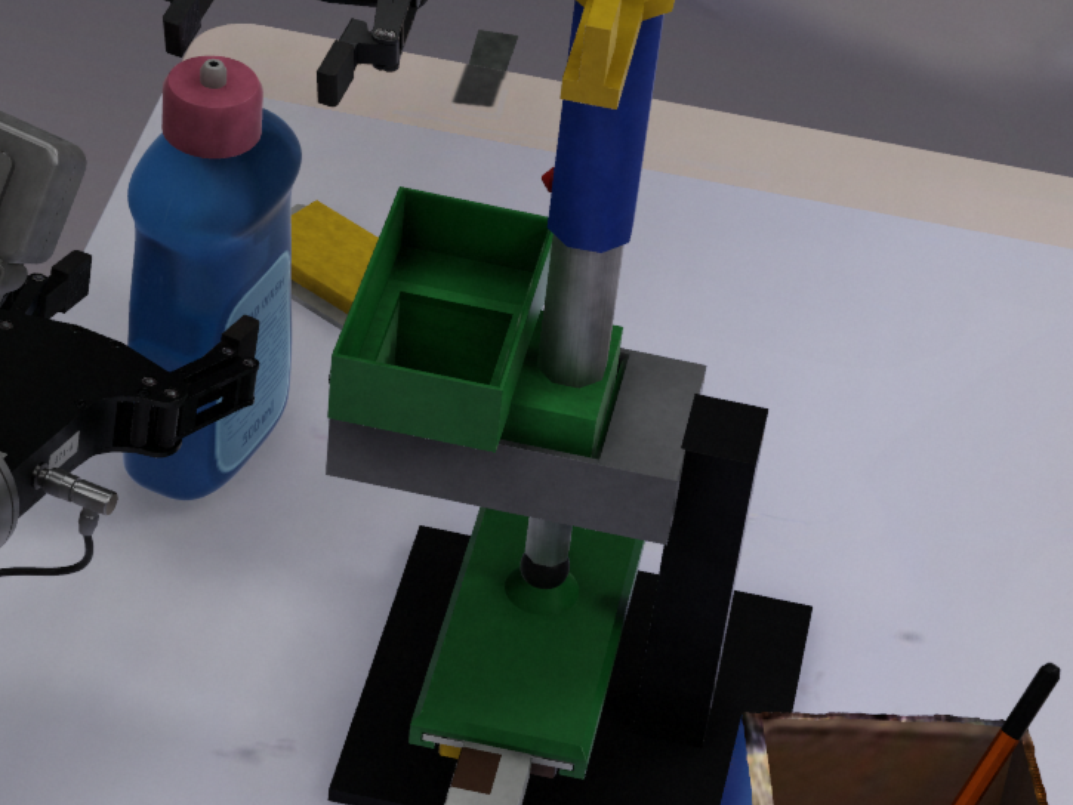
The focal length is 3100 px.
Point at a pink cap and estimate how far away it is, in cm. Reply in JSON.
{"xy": [202, 117], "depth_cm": 117.3}
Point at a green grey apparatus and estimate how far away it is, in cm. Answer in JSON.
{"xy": [444, 277], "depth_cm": 113.9}
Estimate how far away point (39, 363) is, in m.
1.126
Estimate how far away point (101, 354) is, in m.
1.139
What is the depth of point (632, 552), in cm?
121.0
